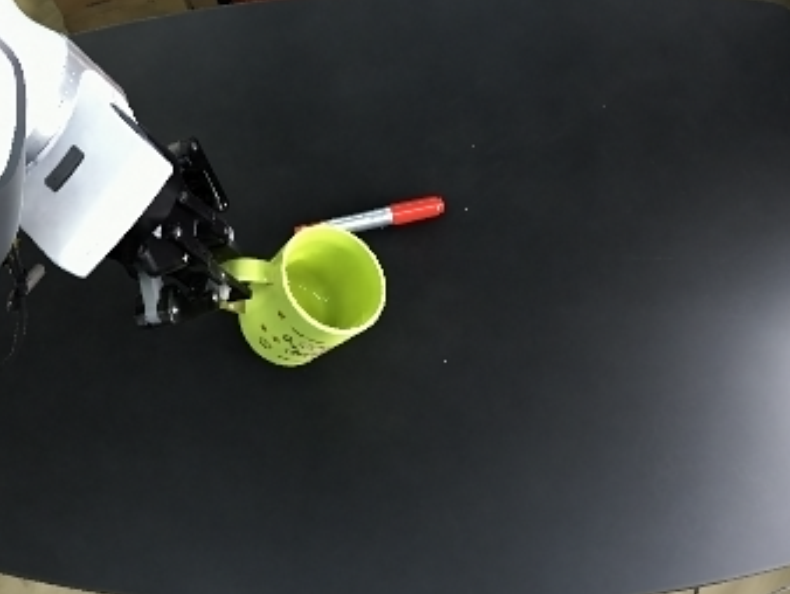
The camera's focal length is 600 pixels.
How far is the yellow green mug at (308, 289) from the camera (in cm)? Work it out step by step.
Actual span ≈ 12.1 cm
Edge pixels: (241, 324), (374, 257)
Span in the image = √((374 - 241)² + (324 - 257)²) = 149 px
Depth = focal length · actual span / span in the image = 600 · 12.1 / 149 = 48.7 cm
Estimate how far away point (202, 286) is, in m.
0.390
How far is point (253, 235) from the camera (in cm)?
58.2
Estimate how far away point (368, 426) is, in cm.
49.0
